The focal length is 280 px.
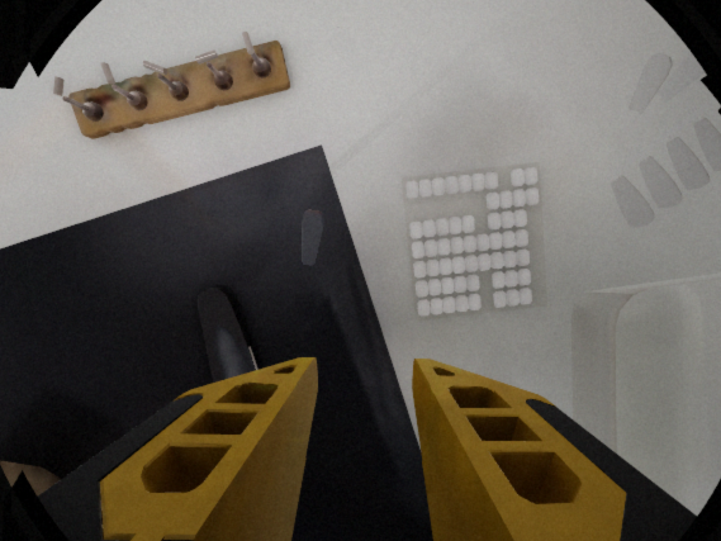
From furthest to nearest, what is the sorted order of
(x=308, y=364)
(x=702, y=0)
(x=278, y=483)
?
(x=308, y=364)
(x=278, y=483)
(x=702, y=0)

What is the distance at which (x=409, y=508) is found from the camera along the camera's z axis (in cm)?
18.4

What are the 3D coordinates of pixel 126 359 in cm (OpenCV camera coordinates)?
(-13.8, 5.1, 17.4)

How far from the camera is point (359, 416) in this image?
0.580ft

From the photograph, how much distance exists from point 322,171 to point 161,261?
0.106 m

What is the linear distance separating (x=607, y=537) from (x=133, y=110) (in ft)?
0.738

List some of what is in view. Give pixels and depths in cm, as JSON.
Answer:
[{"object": "wooden strip", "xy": [180, 90], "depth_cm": 14.8}]

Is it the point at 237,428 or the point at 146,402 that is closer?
the point at 237,428

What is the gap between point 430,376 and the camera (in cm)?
7.8

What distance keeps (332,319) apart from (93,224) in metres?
0.146

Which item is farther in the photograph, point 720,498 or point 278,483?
point 278,483

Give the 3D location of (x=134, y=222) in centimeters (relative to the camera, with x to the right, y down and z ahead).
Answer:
(-12.8, -2.9, 16.4)

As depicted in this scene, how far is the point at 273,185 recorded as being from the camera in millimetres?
161

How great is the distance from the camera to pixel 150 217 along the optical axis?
0.538 feet

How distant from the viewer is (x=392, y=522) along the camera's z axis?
18.5cm

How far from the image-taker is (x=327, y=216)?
0.162 meters

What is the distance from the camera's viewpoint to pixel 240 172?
0.525 ft

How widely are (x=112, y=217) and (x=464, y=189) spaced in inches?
7.87
